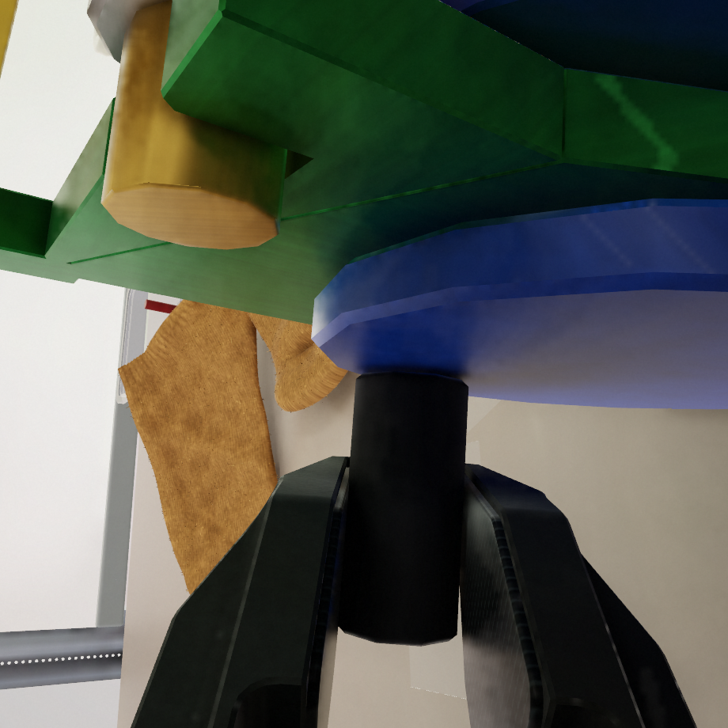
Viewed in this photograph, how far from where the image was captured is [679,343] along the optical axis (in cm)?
6.8

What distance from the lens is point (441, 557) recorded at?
0.092m

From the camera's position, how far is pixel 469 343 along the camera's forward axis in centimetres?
7.5

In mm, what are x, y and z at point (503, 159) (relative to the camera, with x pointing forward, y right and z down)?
(54, 11, -16)

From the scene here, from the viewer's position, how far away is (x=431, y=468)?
0.300ft

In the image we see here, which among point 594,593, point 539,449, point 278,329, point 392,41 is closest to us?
point 392,41

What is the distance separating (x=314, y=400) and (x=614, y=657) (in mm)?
243

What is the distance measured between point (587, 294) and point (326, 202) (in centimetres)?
2.6

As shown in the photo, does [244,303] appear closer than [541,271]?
No

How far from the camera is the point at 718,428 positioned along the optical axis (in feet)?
0.536

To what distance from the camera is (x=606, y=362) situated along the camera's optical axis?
0.265 feet

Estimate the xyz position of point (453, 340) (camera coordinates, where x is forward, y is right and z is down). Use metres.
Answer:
(0.074, 0.010, -0.003)

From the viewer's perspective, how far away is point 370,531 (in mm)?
91

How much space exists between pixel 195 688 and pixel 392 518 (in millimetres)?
35

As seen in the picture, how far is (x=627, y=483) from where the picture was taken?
0.182 meters

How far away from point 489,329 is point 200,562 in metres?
0.315

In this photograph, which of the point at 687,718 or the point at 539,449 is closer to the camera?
the point at 687,718

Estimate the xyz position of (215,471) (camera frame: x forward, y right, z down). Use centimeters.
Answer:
(36.1, -7.7, 5.6)

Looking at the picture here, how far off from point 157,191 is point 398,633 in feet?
0.207

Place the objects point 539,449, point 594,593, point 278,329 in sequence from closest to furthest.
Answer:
point 594,593
point 539,449
point 278,329

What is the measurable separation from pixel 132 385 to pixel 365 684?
20.2cm

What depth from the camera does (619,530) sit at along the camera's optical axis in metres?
0.182
